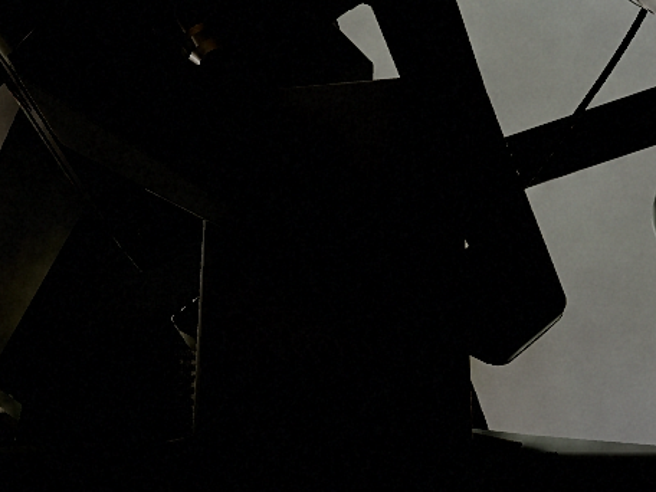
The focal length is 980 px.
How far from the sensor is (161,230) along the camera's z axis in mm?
241

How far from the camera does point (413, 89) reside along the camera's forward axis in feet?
0.490

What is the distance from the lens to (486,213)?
141 mm

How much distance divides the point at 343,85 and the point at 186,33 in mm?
30

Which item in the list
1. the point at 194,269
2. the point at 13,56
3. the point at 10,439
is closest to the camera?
the point at 13,56

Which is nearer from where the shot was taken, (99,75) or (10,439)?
(99,75)

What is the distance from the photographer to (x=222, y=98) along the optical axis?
0.506 feet

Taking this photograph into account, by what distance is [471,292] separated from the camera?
13.8 centimetres

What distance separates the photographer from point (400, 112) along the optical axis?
157 mm

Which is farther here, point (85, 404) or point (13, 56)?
point (85, 404)

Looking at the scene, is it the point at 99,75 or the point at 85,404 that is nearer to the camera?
the point at 99,75

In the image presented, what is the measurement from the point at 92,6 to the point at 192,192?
0.029 meters

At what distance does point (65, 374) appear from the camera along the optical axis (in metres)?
0.744

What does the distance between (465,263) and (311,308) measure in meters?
0.023

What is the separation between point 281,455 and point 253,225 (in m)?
0.032

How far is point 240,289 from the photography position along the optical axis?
14.5 cm

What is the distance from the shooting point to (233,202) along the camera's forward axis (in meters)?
0.138

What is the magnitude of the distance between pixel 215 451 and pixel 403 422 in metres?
0.027

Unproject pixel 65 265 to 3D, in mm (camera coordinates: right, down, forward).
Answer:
(-196, 14, 735)

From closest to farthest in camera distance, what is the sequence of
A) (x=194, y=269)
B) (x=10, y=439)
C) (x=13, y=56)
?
(x=13, y=56) < (x=10, y=439) < (x=194, y=269)

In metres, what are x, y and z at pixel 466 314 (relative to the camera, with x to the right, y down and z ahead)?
(0.019, 0.010, 0.137)

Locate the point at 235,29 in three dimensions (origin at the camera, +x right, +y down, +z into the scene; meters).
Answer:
(-0.013, -0.031, 0.142)
